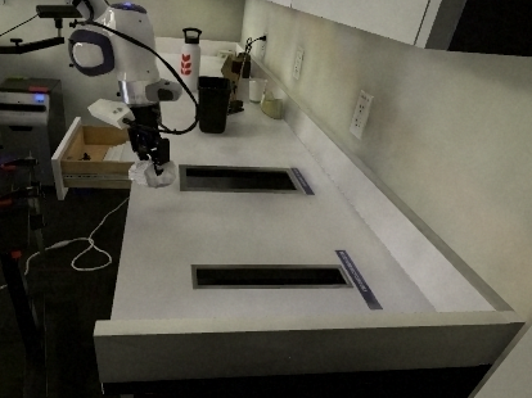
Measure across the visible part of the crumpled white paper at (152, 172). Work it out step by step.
Real span ≈ 11.7 cm
Endpoints: (128, 171), (178, 174)
Apparent span = sqrt((178 - 128)^2 + (174 - 171)^2) = 50 px
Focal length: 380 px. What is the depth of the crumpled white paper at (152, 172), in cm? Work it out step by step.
Depth = focal length * real span / apparent span = 380 * 11.7 / 50 = 88.9 cm
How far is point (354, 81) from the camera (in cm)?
108.3
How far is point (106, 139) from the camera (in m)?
1.615
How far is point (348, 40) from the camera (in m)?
1.116
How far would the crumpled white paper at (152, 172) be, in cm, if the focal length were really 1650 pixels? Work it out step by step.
Depth = focal length * real span / apparent span = 1650 * 11.7 / 50 = 386.1 cm
